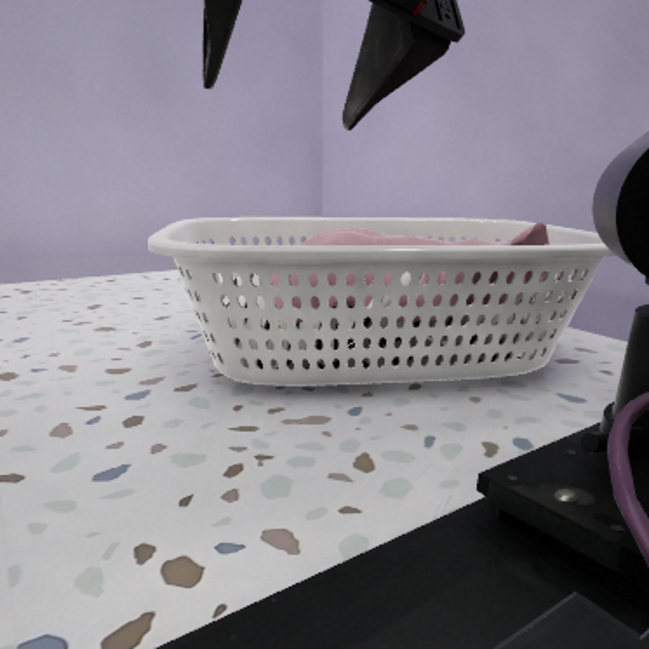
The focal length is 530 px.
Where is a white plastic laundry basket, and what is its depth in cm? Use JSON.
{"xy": [200, 282], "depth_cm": 33.7}
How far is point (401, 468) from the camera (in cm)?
27.8
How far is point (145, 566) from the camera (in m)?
0.206
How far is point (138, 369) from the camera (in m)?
0.412
